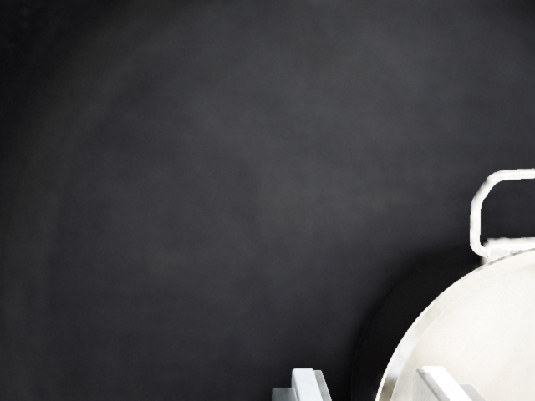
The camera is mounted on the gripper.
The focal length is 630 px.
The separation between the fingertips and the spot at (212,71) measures 3.9 inches.
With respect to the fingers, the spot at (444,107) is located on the right.
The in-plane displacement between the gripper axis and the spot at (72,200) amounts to 3.0 inches to the left and 2.2 inches up.
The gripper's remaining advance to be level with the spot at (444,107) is 0.7 inches.
